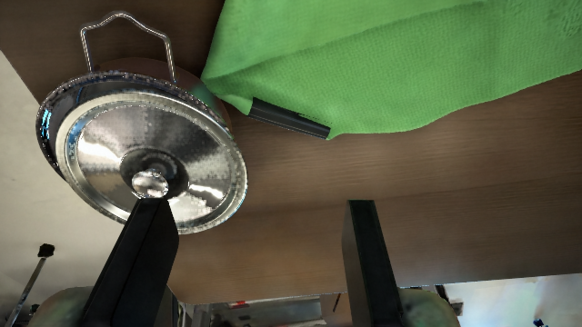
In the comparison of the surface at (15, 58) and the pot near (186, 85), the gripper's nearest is the pot near (186, 85).
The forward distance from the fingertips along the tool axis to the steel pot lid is 64 mm.
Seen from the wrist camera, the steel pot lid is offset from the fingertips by 67 mm to the left.
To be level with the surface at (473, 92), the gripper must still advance 102 mm.
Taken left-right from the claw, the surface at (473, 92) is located 114 mm to the right.
